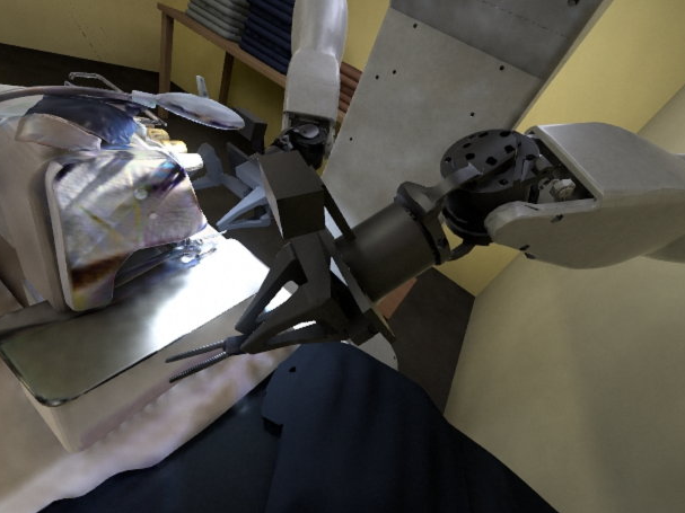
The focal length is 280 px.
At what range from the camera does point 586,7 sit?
205 millimetres

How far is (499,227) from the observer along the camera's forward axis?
17.9 cm

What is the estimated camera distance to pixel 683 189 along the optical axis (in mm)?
174

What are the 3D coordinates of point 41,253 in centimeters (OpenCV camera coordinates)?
(-19.4, -0.2, 18.7)

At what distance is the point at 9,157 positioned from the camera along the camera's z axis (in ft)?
0.532

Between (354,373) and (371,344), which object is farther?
(371,344)

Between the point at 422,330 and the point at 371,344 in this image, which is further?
the point at 422,330

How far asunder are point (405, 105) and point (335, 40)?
29.3cm

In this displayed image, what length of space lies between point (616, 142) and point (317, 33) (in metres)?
0.485

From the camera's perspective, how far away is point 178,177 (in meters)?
0.217

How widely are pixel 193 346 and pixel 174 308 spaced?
4.5 centimetres

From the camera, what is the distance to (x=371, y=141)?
1.172 ft

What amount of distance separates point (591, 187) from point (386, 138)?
22.5 centimetres

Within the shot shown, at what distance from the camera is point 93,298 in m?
0.220

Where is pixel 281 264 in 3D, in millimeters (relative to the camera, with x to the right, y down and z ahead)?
(-43, 6, 204)

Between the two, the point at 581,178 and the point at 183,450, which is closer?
the point at 581,178

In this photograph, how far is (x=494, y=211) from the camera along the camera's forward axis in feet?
0.604
